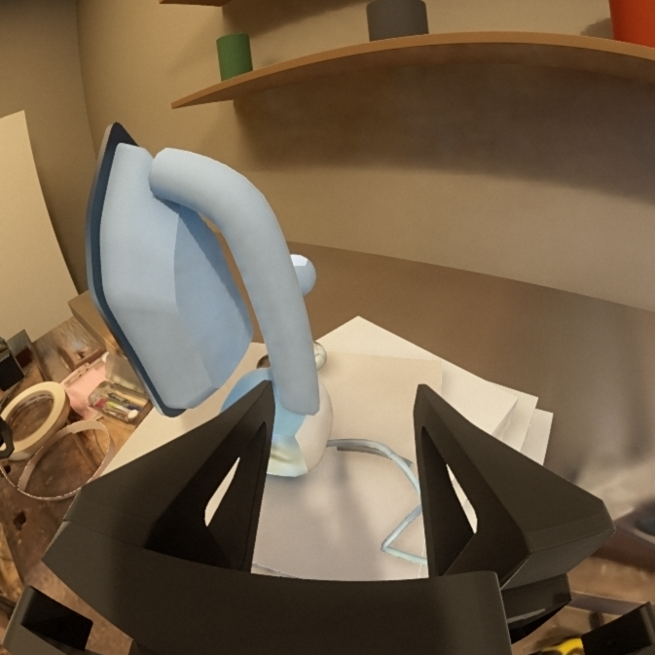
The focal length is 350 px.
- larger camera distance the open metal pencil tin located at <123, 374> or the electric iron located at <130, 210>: the open metal pencil tin
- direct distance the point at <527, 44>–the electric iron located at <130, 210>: 23 inches
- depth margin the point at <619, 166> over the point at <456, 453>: 17 inches
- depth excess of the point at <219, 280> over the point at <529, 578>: 7 inches
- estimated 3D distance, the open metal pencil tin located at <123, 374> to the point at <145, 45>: 61 inches
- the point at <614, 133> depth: 19 inches
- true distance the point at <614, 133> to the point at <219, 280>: 32 inches
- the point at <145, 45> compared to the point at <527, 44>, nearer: the point at <527, 44>
